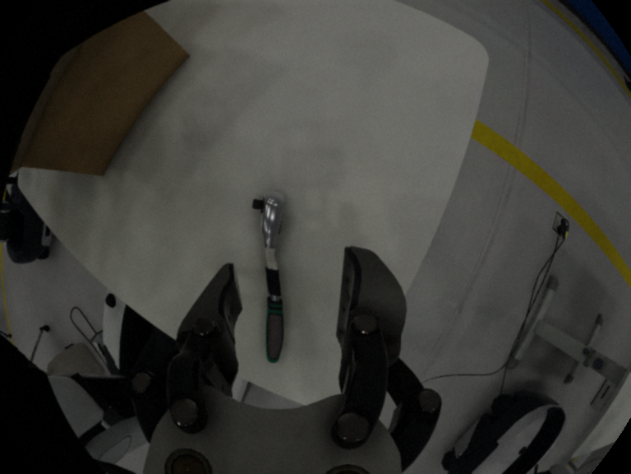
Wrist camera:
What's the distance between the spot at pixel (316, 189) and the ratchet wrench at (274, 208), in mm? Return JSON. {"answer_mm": 56}
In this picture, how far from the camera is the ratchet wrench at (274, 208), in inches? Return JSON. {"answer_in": 9.7}
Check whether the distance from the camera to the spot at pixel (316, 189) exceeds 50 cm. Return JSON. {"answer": false}
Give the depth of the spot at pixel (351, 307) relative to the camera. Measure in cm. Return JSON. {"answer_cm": 8.3}
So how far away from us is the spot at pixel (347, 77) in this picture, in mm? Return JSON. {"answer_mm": 258}
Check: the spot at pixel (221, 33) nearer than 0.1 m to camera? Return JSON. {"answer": false}
